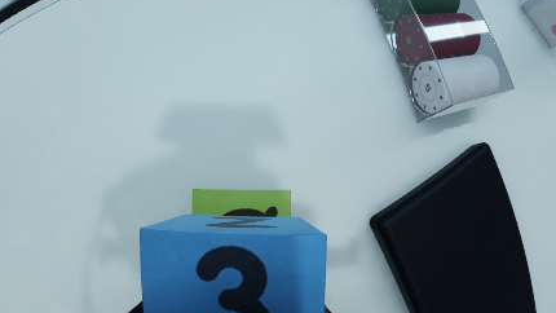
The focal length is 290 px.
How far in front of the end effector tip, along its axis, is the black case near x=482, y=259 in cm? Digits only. 5.2
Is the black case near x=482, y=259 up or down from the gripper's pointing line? down
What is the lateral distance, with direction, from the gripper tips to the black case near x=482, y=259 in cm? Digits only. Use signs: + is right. 17.6
